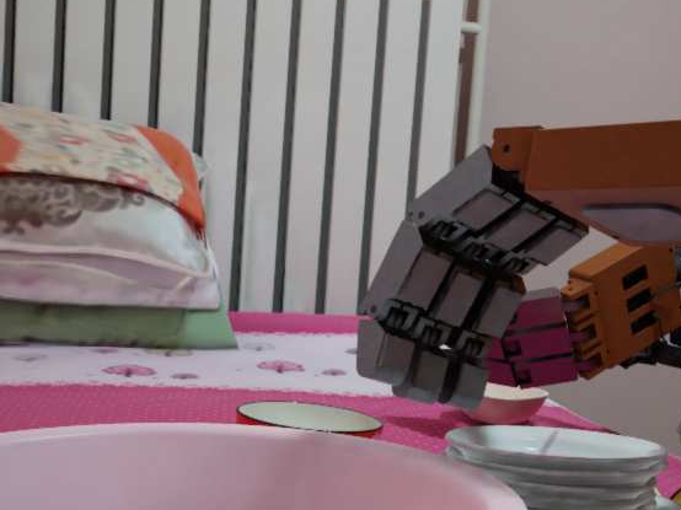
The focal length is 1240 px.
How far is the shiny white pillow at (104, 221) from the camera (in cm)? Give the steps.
Physical size ≈ 10.9 cm
Opposite edges: (100, 257), (110, 183)
Size in pixels = √((110 − 100)² + (257 − 183)²) = 75 px
Distance = focal length × physical size / size in pixels = 1240 × 10.9 / 75 = 180.2 cm
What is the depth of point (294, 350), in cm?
189.0
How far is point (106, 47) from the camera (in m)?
2.154
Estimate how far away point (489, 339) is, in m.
0.819
